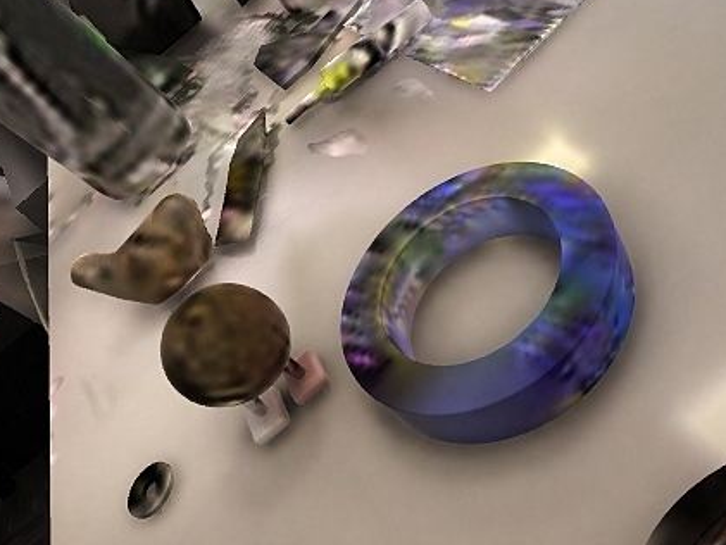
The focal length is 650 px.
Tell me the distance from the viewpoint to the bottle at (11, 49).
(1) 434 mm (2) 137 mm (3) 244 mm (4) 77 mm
1

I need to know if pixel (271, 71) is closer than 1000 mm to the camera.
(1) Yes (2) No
1

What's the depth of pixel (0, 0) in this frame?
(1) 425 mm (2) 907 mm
1

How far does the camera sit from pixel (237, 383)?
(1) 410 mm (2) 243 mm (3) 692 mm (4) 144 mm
2

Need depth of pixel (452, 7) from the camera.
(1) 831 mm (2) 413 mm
2

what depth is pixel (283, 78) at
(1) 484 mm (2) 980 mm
1

